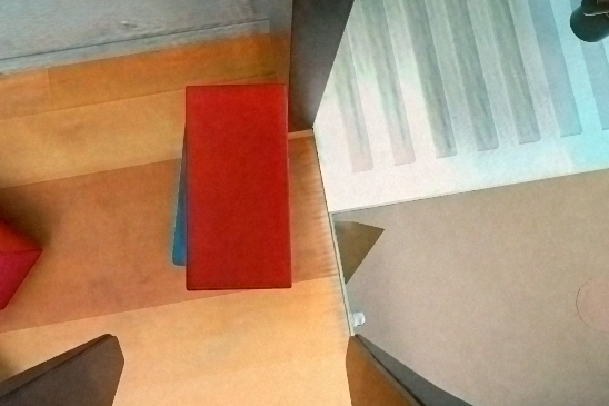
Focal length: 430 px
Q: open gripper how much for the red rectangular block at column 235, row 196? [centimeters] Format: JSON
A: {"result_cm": 3.0}
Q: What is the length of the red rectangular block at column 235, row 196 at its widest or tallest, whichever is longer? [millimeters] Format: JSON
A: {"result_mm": 59}
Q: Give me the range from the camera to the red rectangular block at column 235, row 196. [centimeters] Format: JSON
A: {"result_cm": 12.2}
